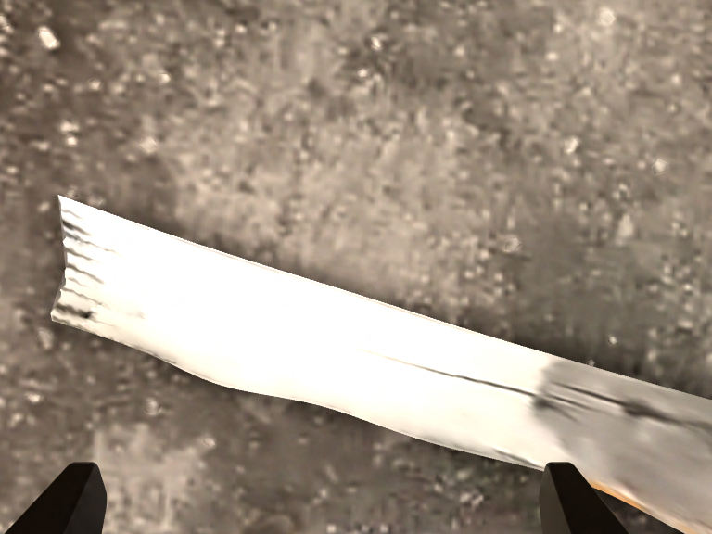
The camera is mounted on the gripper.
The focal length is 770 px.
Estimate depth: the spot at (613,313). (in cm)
I'd estimate 38.1 centimeters.
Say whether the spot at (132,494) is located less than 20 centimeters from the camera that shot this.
Nope.
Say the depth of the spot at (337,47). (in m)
Close to 0.388 meters.
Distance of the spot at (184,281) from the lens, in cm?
It's 34.7 centimeters away.
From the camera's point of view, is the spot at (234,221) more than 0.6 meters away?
Nope.
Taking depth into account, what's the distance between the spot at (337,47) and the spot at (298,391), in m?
It's about 0.173 meters.
